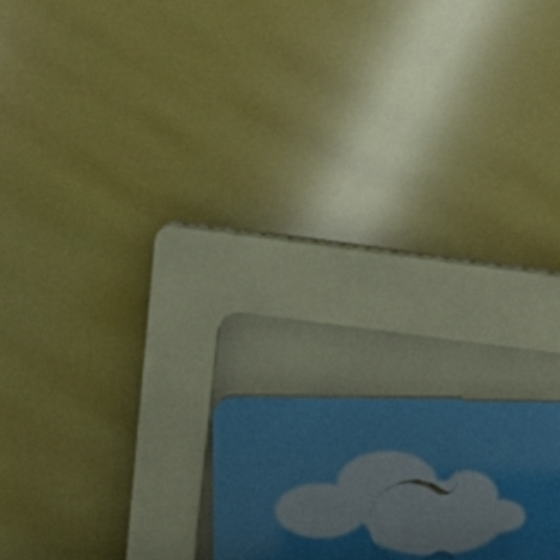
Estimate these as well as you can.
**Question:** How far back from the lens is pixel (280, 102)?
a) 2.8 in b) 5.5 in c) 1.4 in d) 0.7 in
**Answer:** b) 5.5 in

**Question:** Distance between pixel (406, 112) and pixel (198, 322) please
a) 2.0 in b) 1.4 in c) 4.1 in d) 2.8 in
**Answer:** b) 1.4 in

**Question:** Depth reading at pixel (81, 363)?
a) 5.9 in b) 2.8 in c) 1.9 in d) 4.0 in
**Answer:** a) 5.9 in

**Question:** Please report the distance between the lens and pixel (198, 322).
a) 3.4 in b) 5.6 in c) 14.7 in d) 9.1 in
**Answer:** b) 5.6 in

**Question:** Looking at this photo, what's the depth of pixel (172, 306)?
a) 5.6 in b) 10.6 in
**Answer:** a) 5.6 in

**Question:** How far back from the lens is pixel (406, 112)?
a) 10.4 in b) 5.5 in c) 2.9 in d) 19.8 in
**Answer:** b) 5.5 in

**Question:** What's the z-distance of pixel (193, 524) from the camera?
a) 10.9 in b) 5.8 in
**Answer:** b) 5.8 in

